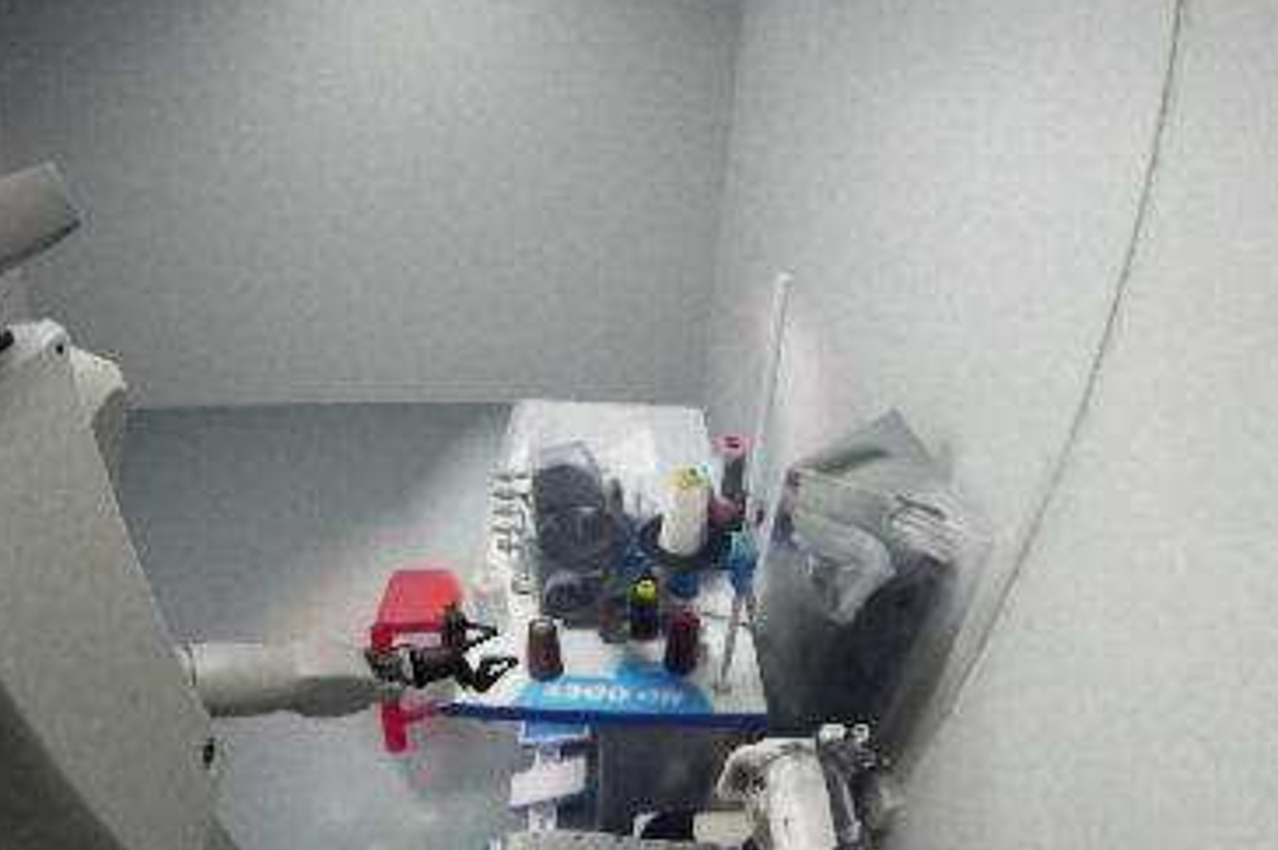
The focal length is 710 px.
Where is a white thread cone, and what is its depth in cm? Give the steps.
Pixel: (688, 508)
Endpoints: (684, 468), (684, 551)
Apparent size = 551 - 468 = 83 px
Actual size ≈ 12.1 cm
Depth = focal length * actual size / apparent size = 710 * 12.1 / 83 = 103.5 cm
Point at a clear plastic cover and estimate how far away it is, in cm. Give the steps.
Pixel: (838, 568)
Endpoints: (791, 523), (869, 594)
Apparent size = sqrt((869 - 791)^2 + (594 - 523)^2) = 105 px
Actual size ≈ 17.6 cm
Depth = focal length * actual size / apparent size = 710 * 17.6 / 105 = 119.0 cm
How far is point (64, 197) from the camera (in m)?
0.269
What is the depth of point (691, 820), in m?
1.323
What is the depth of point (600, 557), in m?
0.993
